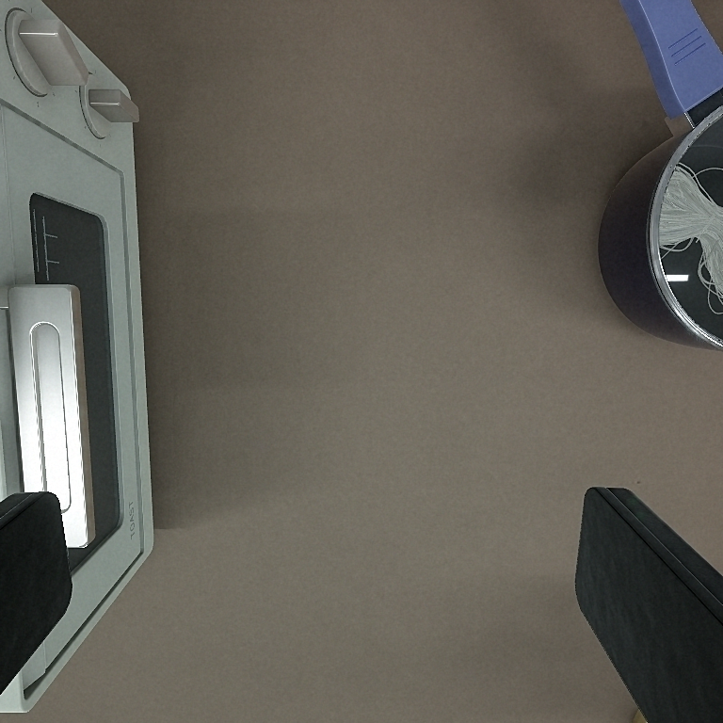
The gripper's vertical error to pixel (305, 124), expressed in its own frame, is 137 millimeters up.
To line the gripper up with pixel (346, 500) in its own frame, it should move 6 millimeters to the left and 169 millimeters down.
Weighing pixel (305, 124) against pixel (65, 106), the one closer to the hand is pixel (65, 106).
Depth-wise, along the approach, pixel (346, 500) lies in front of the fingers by 308 millimeters.
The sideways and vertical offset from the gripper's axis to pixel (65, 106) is 160 millimeters to the left and 121 millimeters up.
